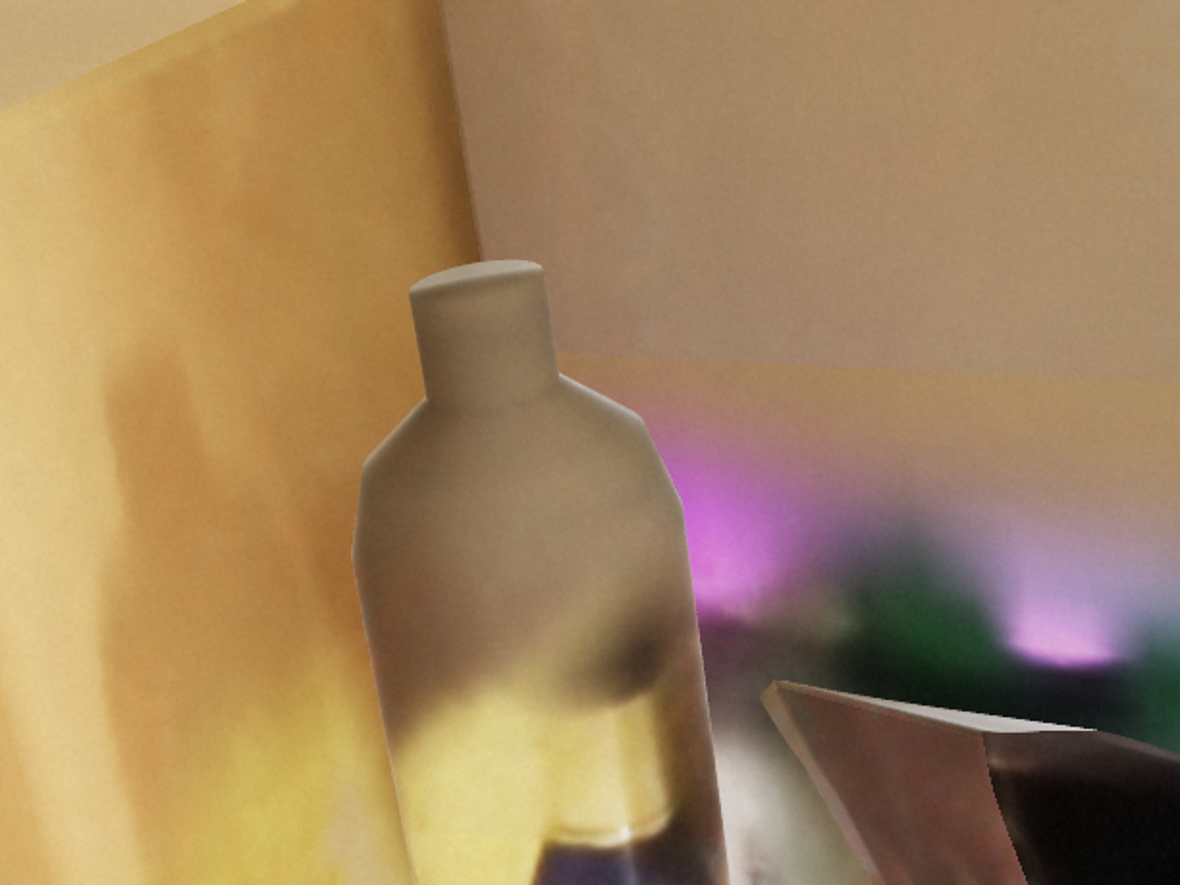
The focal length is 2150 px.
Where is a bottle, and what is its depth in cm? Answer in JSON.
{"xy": [488, 729], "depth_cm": 47.6}
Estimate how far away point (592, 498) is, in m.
0.460
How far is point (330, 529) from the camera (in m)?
0.622
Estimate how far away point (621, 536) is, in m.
0.464
